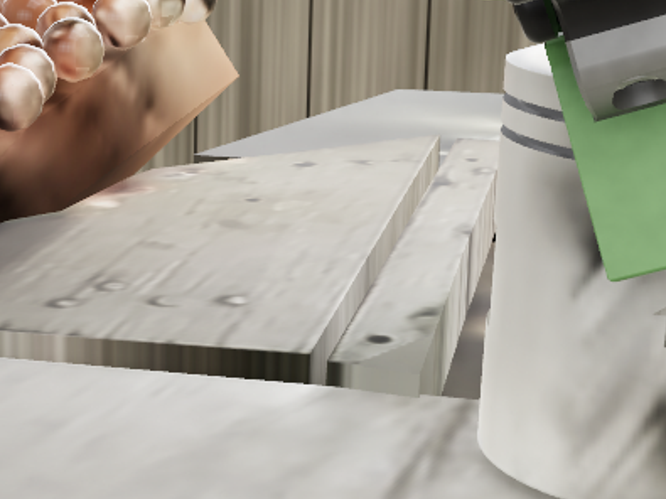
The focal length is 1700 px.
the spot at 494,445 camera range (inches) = 11.4
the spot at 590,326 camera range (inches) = 10.5
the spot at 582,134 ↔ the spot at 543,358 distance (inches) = 1.7
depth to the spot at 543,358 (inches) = 10.8
